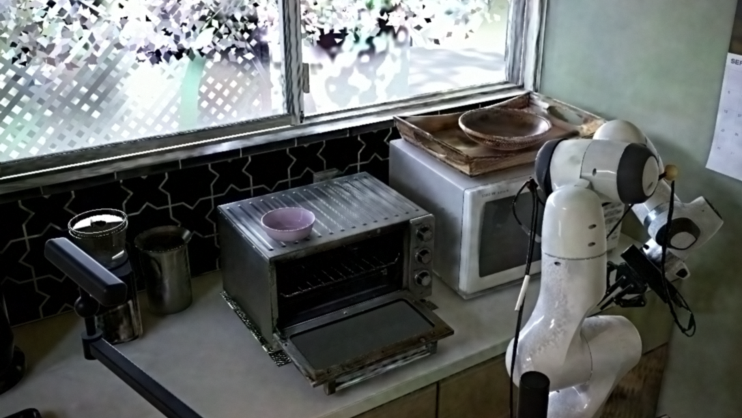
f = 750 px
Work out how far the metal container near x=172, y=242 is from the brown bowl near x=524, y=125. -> The distance is about 0.99 m.
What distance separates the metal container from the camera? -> The depth is 1.83 m.
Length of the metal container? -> That's around 0.21 m.
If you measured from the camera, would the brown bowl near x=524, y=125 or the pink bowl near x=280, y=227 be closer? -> The pink bowl is closest.
